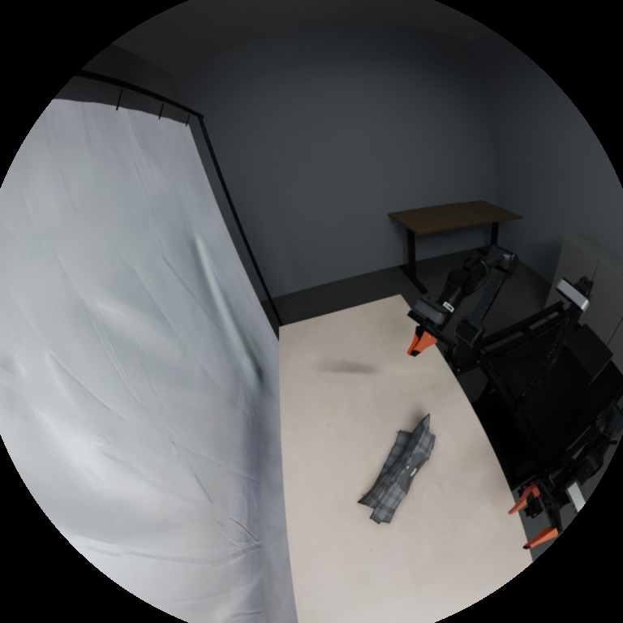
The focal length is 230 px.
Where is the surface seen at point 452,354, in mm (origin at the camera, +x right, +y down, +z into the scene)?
(537, 163, 758)

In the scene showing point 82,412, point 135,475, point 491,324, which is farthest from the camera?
point 491,324

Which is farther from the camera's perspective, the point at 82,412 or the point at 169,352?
the point at 169,352

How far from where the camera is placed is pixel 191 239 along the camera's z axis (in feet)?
2.32

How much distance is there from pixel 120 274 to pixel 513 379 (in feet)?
4.07

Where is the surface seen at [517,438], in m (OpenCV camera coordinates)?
(0.930, 0.572, 0.626)

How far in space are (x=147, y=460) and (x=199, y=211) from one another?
2.856 feet

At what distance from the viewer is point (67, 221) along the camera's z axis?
0.723 feet

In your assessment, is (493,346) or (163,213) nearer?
(163,213)

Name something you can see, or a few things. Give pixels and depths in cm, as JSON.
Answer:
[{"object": "plaid shirt", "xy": [382, 492], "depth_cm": 43.8}, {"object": "stand", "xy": [221, 177], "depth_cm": 98.0}]

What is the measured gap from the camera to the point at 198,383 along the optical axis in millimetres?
562

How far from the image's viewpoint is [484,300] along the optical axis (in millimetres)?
618

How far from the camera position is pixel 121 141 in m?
0.34

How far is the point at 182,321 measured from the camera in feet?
1.86

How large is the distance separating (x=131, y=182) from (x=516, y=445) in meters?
1.72

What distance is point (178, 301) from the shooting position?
22.53 inches

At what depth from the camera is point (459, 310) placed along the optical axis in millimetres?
1932

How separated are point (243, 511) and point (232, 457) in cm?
18.3
